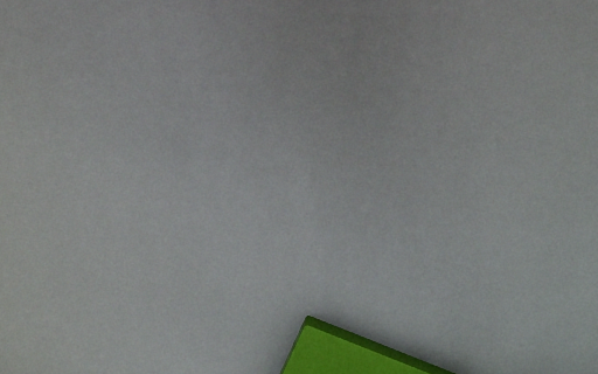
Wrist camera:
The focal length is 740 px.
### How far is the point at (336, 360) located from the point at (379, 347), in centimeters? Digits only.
0.6

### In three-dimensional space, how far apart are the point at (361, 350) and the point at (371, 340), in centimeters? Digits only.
0.3

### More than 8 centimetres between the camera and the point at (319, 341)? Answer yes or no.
yes

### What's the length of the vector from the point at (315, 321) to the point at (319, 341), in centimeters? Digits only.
0.3

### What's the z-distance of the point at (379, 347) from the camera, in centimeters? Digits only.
10.2

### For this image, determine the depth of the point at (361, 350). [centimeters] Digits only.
10.1

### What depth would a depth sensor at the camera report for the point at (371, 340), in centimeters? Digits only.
10.4

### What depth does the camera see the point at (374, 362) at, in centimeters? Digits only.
10.1

